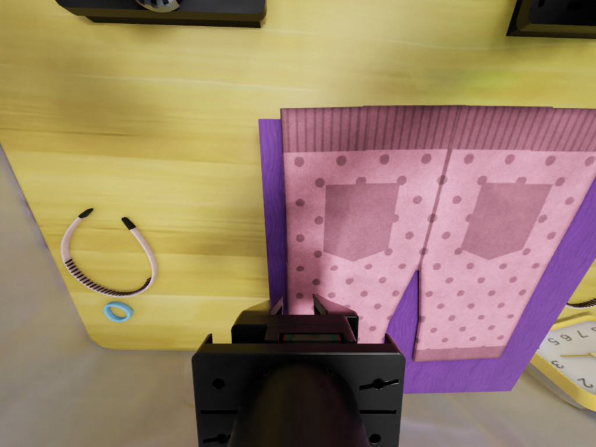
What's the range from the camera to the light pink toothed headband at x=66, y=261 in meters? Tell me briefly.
About 0.278 m.
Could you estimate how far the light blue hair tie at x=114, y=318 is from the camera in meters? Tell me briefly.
About 0.320 m from the camera.
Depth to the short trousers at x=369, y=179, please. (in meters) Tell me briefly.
0.157 m from the camera.
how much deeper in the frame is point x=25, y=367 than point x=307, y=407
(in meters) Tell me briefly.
I'd say 0.197 m.
